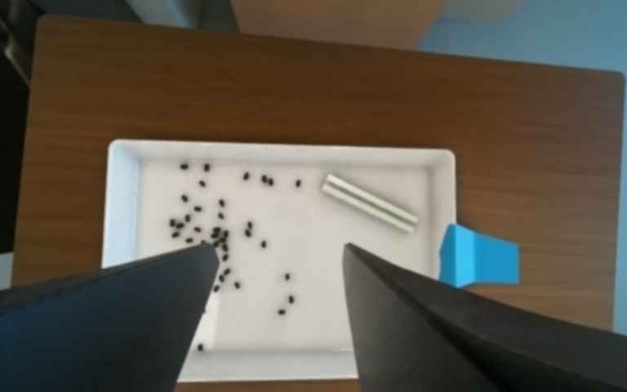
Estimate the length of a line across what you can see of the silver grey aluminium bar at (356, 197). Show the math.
Physical size ≈ 12.1 cm
Edges: (324, 182), (413, 225)
Apparent size = √((413 − 324)² + (225 − 182)²) = 99 px
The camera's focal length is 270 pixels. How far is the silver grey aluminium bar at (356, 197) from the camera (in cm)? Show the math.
Depth = focal length × physical size ÷ apparent size = 270 × 12.1 ÷ 99 = 33.0 cm
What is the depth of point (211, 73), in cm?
34.3
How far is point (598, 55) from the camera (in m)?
1.188
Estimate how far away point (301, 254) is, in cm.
33.5
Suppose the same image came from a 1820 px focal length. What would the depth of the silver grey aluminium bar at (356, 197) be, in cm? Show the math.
Depth = focal length × physical size ÷ apparent size = 1820 × 12.1 ÷ 99 = 222.4 cm
